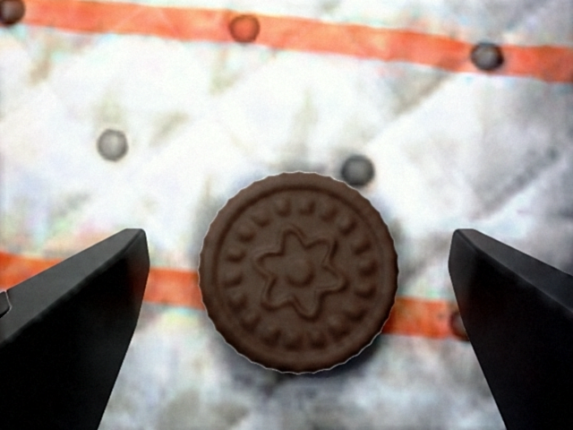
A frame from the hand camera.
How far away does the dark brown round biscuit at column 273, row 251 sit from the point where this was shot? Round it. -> 12 centimeters
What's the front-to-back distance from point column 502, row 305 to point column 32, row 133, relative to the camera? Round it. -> 4 centimeters
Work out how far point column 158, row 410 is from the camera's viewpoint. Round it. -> 13 centimeters
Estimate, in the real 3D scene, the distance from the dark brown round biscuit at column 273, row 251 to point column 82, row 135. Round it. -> 6 centimeters
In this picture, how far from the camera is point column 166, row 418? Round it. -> 13 centimeters
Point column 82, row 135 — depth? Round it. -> 13 centimeters
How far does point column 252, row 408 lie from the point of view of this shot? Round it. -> 13 centimeters
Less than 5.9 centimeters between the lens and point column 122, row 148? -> No
